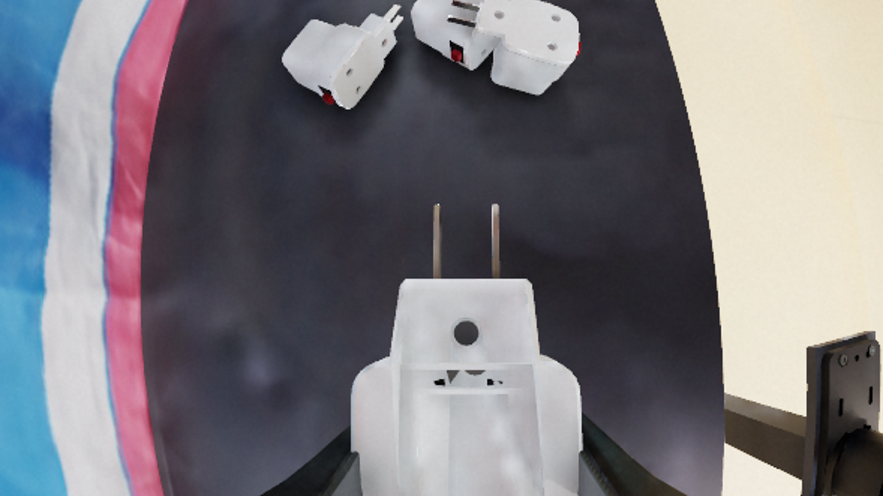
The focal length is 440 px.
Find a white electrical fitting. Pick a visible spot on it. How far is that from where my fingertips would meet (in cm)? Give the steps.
Where the fingertips would meet: at (468, 435), depth ≈ 9.3 cm
White electrical fitting: at (451, 426), depth ≈ 7.8 cm
Ahead = object depth − fingertip depth = 7.8 − 9.3 = -1.5 cm
Right of the fingertips ≈ -0.2 cm
Down from the fingertips ≈ -0.8 cm
Straight-line distance = √(ahead² + right² + down²) = √((-1.5)² + (-0.2)² + (-0.8)²) = 1.7 cm
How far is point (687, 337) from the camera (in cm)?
25.8
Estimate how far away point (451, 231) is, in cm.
26.2
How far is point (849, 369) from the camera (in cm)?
24.7
